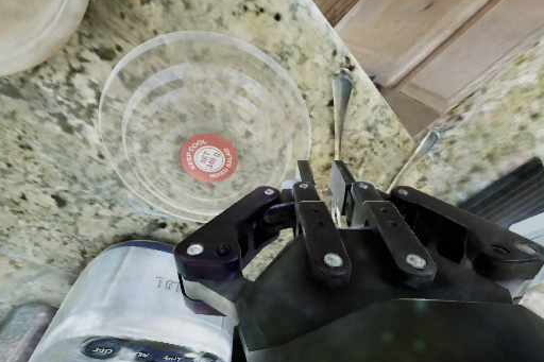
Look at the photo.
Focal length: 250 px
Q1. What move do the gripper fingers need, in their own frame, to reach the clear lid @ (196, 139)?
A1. Approximately 10.1 cm left, 0.8 cm up and 5.7 cm forward.

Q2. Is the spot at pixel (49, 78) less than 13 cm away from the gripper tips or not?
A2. no

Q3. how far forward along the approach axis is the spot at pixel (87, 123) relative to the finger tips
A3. The spot at pixel (87, 123): 8.5 cm.

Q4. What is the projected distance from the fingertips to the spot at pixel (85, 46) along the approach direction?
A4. 7.9 cm ahead.

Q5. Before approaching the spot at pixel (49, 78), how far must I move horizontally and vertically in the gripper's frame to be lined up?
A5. The sideways and vertical offset from the gripper's axis to the spot at pixel (49, 78) is 22.6 cm left and 5.8 cm up.

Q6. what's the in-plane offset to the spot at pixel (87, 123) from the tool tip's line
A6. 21.3 cm left and 1.6 cm up.

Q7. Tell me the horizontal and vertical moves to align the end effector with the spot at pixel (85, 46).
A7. 18.7 cm left and 8.2 cm up, roughly.

